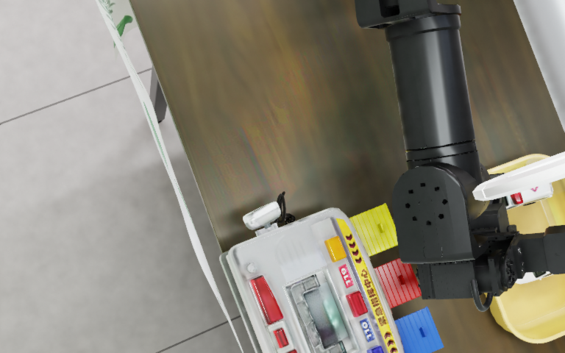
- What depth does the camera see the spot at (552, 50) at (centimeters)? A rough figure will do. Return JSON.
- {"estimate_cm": 15}
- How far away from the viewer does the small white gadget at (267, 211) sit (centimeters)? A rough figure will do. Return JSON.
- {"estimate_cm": 99}
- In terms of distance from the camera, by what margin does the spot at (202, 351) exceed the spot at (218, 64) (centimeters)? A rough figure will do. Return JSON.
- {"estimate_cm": 67}
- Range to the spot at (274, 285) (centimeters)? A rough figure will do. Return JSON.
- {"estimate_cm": 96}
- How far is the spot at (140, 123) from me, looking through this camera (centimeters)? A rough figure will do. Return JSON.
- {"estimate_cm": 186}
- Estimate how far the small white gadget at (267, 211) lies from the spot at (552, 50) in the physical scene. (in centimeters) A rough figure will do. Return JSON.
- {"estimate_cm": 84}
